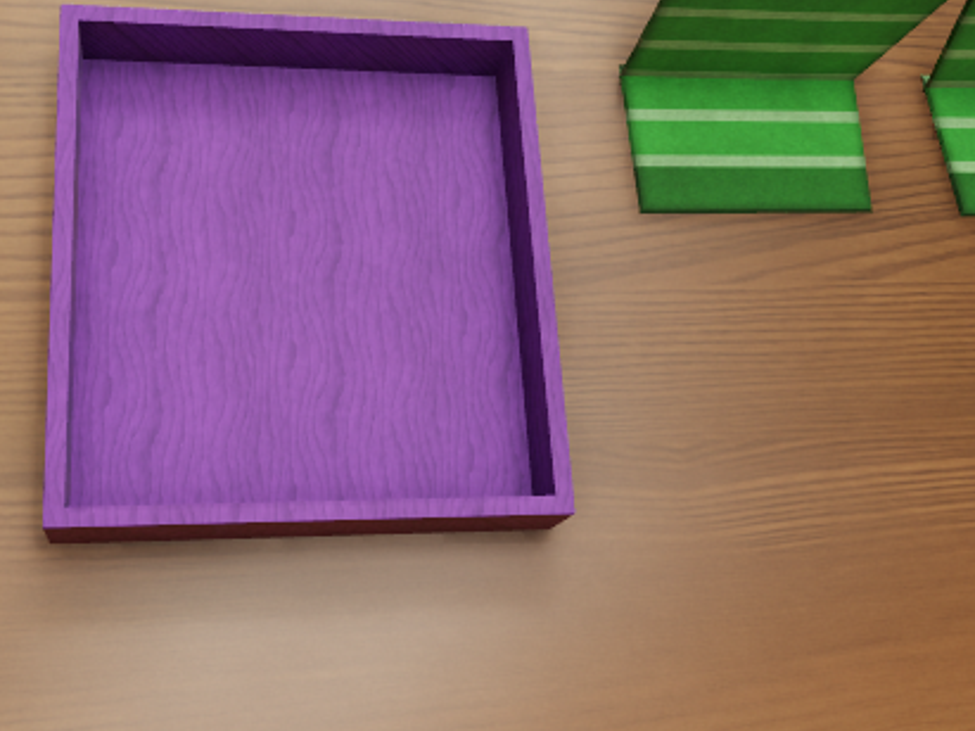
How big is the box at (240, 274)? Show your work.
Actual size ≈ 21.6 cm
Edges: (52, 274), (552, 274)
Size in pixels = 552 − 52 = 500 px
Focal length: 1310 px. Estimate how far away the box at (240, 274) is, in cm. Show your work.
Depth = focal length × actual size ÷ size in pixels = 1310 × 21.6 ÷ 500 = 56.6 cm
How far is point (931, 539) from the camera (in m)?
0.626
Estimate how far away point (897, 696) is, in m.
0.597
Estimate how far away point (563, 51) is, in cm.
67.8
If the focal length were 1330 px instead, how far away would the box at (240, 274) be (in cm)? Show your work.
Depth = focal length × actual size ÷ size in pixels = 1330 × 21.6 ÷ 500 = 57.5 cm
